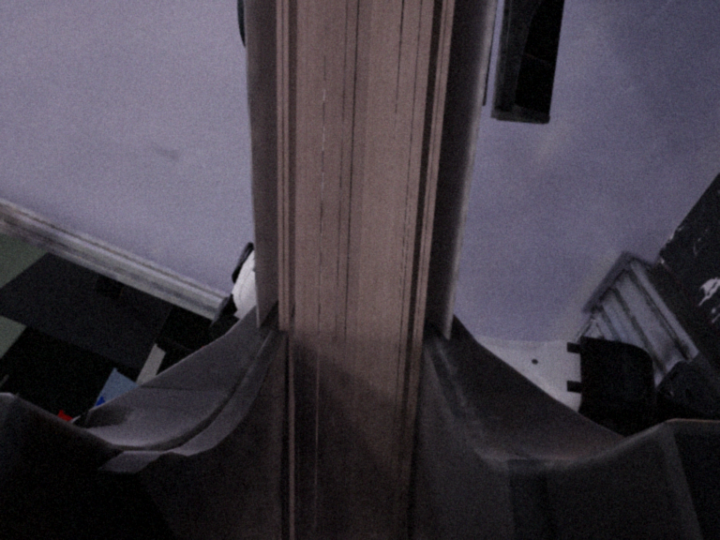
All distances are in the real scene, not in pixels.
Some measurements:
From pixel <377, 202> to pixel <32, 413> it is 7.1 cm.
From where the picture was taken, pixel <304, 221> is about 10.5 cm away.
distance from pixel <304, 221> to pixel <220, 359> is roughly 2.3 cm
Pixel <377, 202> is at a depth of 10.3 cm.
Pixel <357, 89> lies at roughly 9.7 cm from the camera.
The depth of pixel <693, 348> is 74.1 cm.
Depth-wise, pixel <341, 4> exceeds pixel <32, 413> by 5.6 cm.
